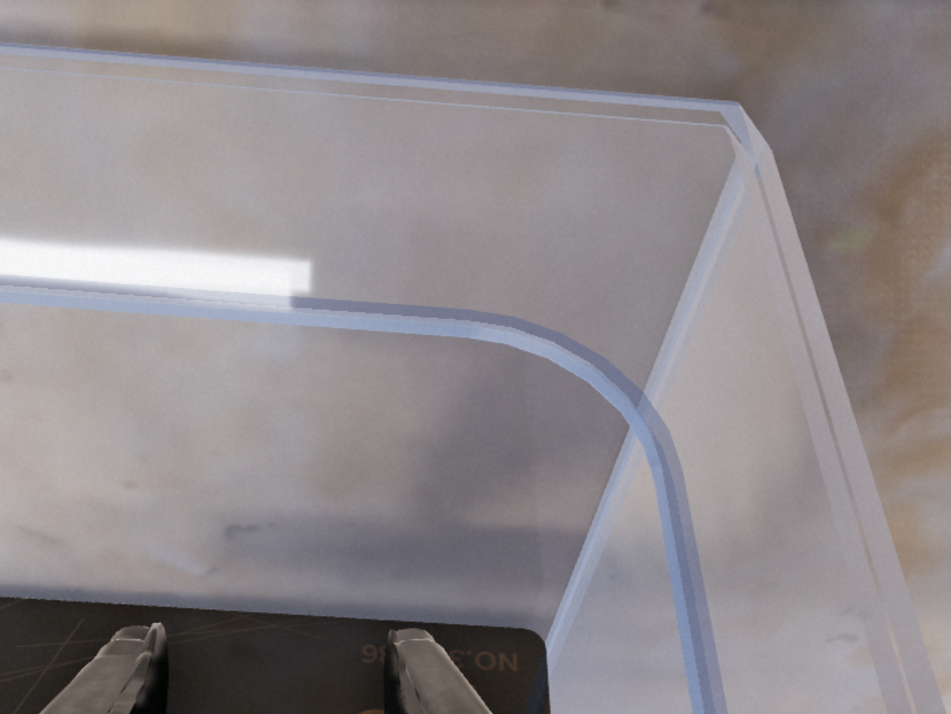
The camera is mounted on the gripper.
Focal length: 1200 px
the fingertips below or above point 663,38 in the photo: Below.
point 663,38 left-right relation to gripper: Right.
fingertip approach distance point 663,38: 1.6cm.
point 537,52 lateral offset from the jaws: 2.4cm right.
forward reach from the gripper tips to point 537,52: 1.7cm.
